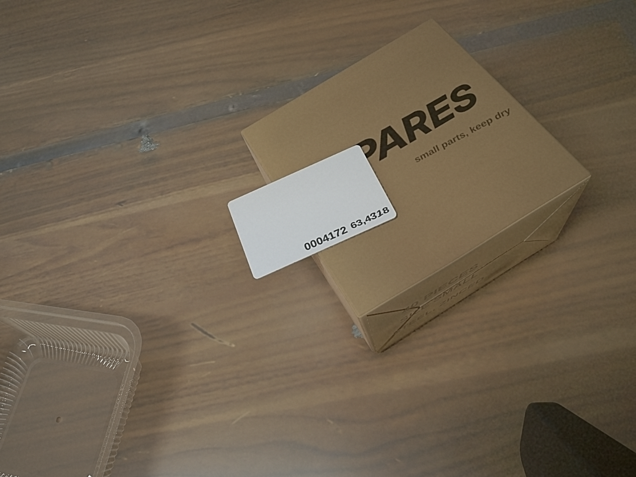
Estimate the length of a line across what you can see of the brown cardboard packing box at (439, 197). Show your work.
Actual span ≈ 16.5 cm
Endpoints: (354, 63), (492, 279)
Span in the image = √((492 - 354)² + (279 - 63)²) = 256 px
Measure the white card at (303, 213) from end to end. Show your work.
Actual span ≈ 8.7 cm
Endpoints: (241, 241), (378, 180)
Span in the image = √((378 - 241)² + (241 - 180)²) = 150 px
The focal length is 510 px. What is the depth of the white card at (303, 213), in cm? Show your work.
Distance = focal length · actual span / span in the image = 510 · 8.7 / 150 = 29.6 cm
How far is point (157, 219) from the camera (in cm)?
41.1
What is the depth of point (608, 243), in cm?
34.5
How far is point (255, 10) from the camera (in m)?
0.49
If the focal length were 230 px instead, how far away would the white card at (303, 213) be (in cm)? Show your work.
Distance = focal length · actual span / span in the image = 230 · 8.7 / 150 = 13.3 cm
